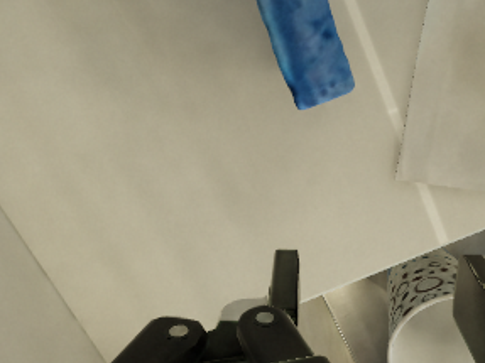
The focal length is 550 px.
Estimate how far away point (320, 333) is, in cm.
39.7
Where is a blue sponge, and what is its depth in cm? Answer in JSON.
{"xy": [310, 24], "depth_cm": 16.3}
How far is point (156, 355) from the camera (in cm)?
10.9
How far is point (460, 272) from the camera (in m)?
0.163
